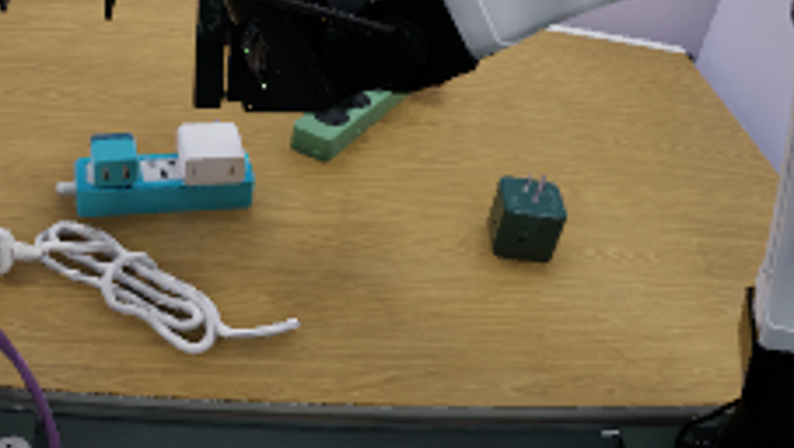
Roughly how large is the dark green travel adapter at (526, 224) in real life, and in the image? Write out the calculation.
Physical size ≈ 7.3 cm
Opposite edges: (526, 178), (526, 261)
Size in the image = 261 − 178 = 83 px
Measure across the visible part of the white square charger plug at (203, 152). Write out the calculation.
Physical size ≈ 5.6 cm
Opposite edges: (178, 152), (244, 152)
Size in the image = 244 − 178 = 66 px
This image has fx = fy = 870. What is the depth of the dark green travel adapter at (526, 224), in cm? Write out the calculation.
Distance = focal length × physical size / size in the image = 870 × 7.3 / 83 = 76.5 cm
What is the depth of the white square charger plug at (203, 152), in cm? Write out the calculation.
Distance = focal length × physical size / size in the image = 870 × 5.6 / 66 = 73.8 cm
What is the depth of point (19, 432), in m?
0.497
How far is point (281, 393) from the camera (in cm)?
59.1
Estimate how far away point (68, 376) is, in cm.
55.2
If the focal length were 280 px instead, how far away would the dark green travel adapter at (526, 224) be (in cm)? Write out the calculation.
Distance = focal length × physical size / size in the image = 280 × 7.3 / 83 = 24.6 cm
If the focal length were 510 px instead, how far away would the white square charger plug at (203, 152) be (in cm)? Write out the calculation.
Distance = focal length × physical size / size in the image = 510 × 5.6 / 66 = 43.3 cm
